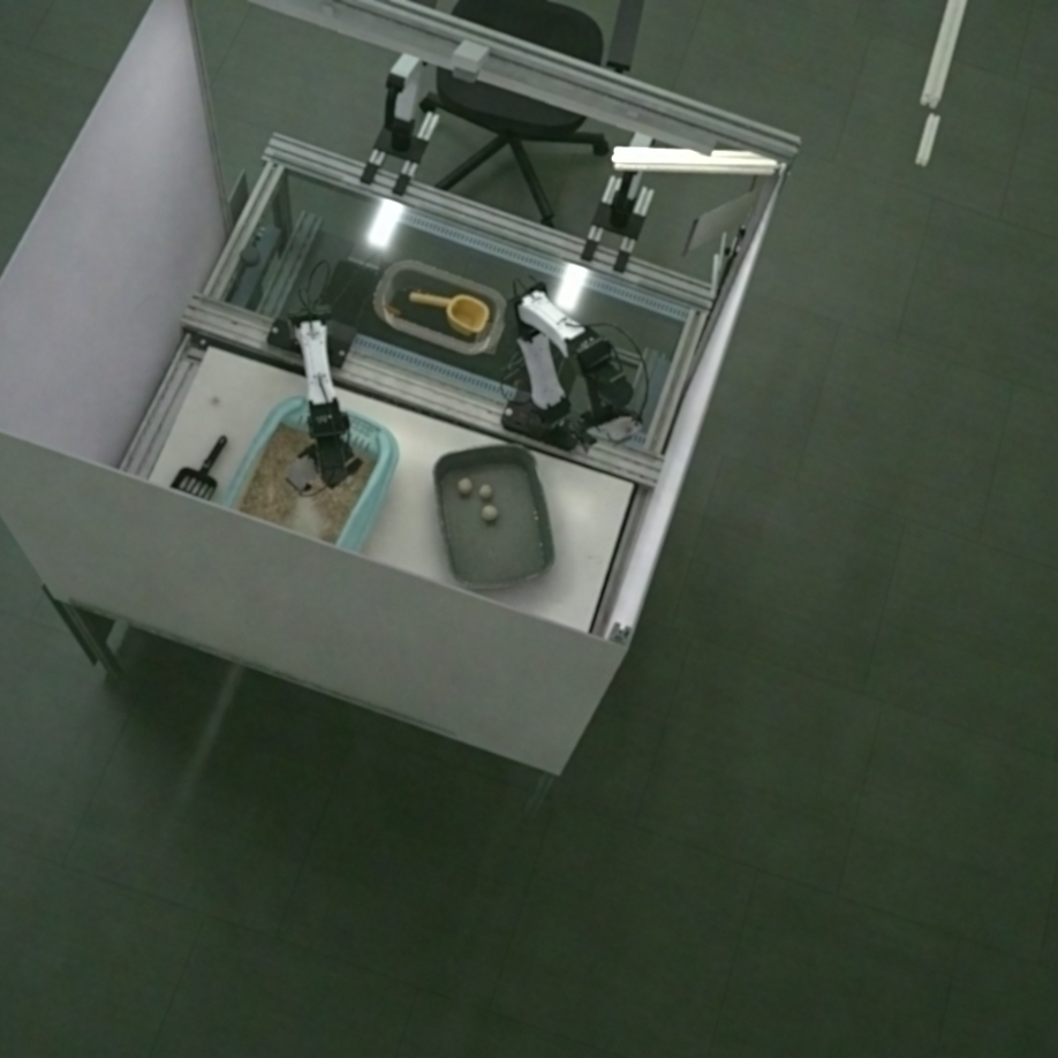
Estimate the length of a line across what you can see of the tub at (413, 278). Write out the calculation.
True span: about 32.6 cm
Opposite edges: (379, 285), (502, 329)
Span in the image = sqrt((502 - 379)^2 + (329 - 285)^2) = 131 px
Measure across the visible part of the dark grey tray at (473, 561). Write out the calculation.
True span: about 34.9 cm
Opposite edges: (480, 445), (506, 585)
Span in the image = sqrt((506 - 480)^2 + (585 - 445)^2) = 142 px
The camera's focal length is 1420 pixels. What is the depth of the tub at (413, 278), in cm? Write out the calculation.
Depth = focal length * true span / span in the image = 1420 * 32.6 / 131 = 353.4 cm
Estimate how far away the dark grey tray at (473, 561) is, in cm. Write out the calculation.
Depth = focal length * true span / span in the image = 1420 * 34.9 / 142 = 349.0 cm
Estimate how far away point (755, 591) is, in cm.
427.8
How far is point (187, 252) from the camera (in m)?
3.40
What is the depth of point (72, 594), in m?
3.23
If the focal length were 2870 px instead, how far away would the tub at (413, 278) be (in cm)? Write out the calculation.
Depth = focal length * true span / span in the image = 2870 * 32.6 / 131 = 714.2 cm
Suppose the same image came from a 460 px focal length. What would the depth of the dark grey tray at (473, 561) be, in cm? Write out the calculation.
Depth = focal length * true span / span in the image = 460 * 34.9 / 142 = 113.1 cm
